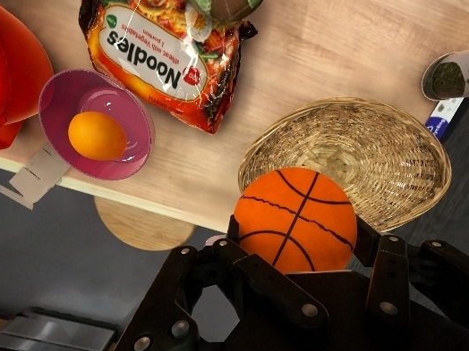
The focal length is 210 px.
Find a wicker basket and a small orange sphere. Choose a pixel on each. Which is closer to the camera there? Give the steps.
Wicker basket: pixel (319, 153), depth ≈ 29.1 cm
Small orange sphere: pixel (95, 137), depth ≈ 23.7 cm
Depths: 23.7 < 29.1
Closer to the camera: small orange sphere
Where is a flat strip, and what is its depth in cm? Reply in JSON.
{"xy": [45, 169], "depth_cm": 30.7}
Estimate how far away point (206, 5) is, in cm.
17.9
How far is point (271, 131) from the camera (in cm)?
22.5
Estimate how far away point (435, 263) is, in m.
0.105
